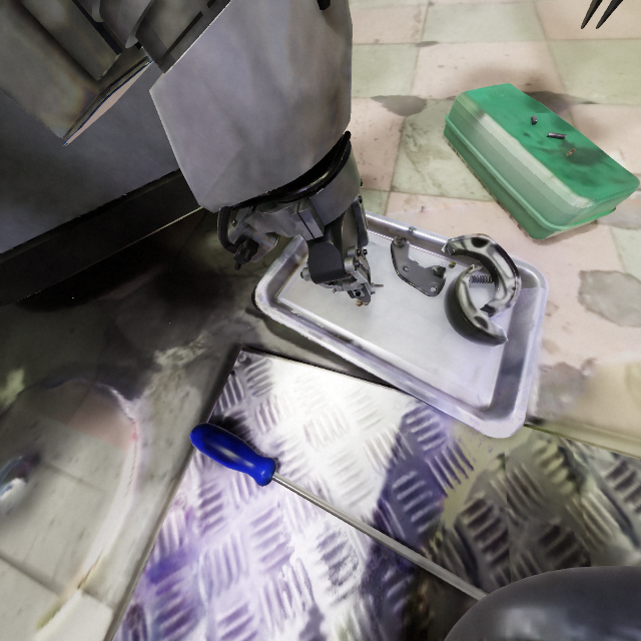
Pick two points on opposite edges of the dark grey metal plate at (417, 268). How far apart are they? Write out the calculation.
Physical size ~ 8.5 cm
Opposite edges: (390, 249), (442, 287)
Size in pixels = sqrt((442 - 390)**2 + (287 - 249)**2) = 64 px
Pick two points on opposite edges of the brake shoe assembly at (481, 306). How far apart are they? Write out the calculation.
Physical size ~ 13.1 cm
Opposite edges: (480, 233), (482, 346)
Size in pixels = sqrt((482 - 480)**2 + (346 - 233)**2) = 113 px
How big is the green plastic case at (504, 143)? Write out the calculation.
Physical size ~ 28.3 cm
Opposite edges: (453, 103), (597, 218)
Size in pixels = sqrt((597 - 453)**2 + (218 - 103)**2) = 184 px
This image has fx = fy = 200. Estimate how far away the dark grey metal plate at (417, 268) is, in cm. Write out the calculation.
Distance from the camera = focal length * physical size / size in pixels = 200 * 8.5 / 64 = 26.6 cm
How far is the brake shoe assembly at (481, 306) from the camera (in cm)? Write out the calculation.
Distance from the camera = focal length * physical size / size in pixels = 200 * 13.1 / 113 = 23.2 cm
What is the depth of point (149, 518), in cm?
19.1
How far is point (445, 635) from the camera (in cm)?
14.7
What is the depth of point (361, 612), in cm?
15.4
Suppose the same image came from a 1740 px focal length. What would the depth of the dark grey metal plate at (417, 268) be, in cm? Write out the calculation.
Distance from the camera = focal length * physical size / size in pixels = 1740 * 8.5 / 64 = 231.1 cm
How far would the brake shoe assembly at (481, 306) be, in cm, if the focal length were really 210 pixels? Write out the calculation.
Distance from the camera = focal length * physical size / size in pixels = 210 * 13.1 / 113 = 24.3 cm
